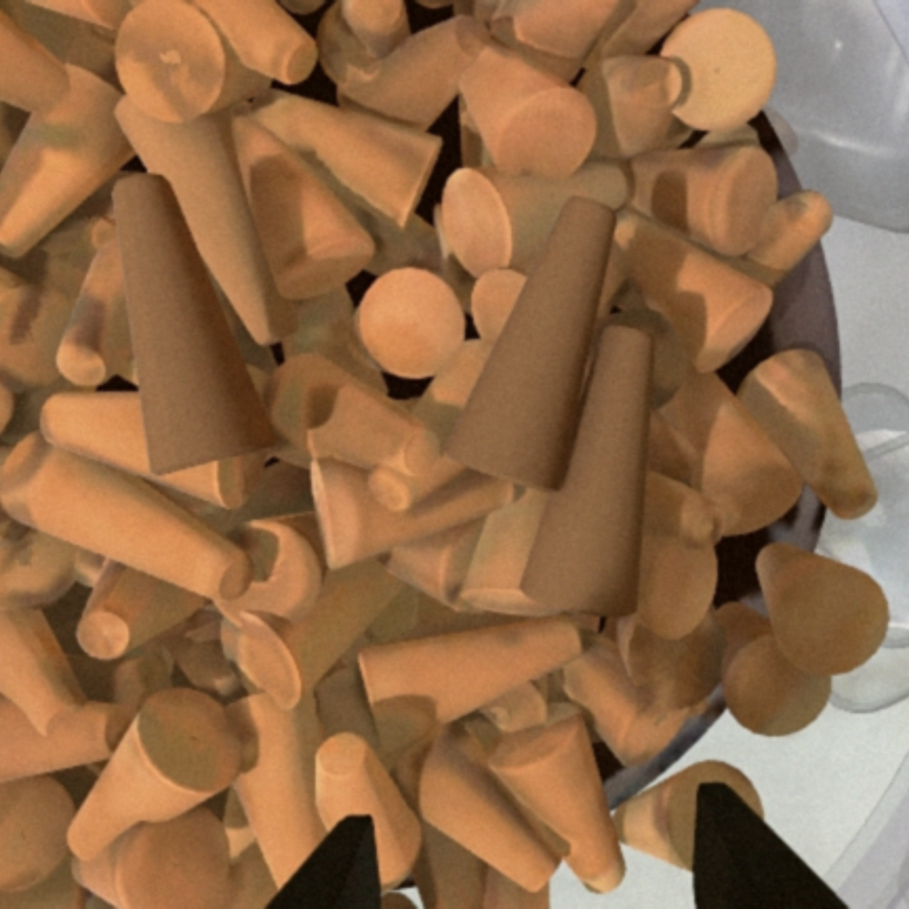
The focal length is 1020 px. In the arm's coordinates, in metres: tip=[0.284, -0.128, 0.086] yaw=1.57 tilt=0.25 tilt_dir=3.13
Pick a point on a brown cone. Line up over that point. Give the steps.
Brown cone: at (207, 386)
Spot straight below the gripper: (532, 655)
Offset right in the image ≈ -0.042 m
Offset up in the image ≈ 0.047 m
Image right, in the arm's axes = (cos(yaw), sin(yaw)) = (cos(1.57), sin(1.57)) = (0.001, 1.000)
Image up, in the arm's axes = (-sin(yaw), cos(yaw)) = (-1.000, 0.001)
Move = offset right × image right + offset up × image up = -0.042 × (0.001, 1.000) + 0.047 × (-1.000, 0.001) = (-0.047, -0.042) m
Target = tip + move = (0.284, -0.128) + (-0.047, -0.042) = (0.237, -0.170) m
Distance to move = √((-0.047)² + (-0.042)²) = 0.063 m
Lined up before moving (within 0.02 m)? 0.063 ≥ 0.02, so no
